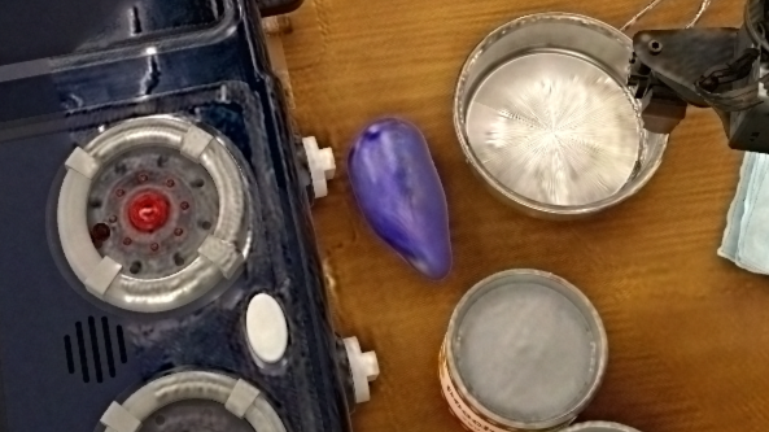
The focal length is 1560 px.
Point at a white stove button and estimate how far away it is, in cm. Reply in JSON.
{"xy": [258, 324], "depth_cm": 65.8}
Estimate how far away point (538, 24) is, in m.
0.728
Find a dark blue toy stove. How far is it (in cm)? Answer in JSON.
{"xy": [95, 38], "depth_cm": 74.7}
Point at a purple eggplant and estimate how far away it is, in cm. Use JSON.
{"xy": [383, 182], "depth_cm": 69.0}
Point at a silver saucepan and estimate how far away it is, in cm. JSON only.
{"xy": [532, 151], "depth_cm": 73.2}
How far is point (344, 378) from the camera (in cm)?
65.9
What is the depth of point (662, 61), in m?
0.597
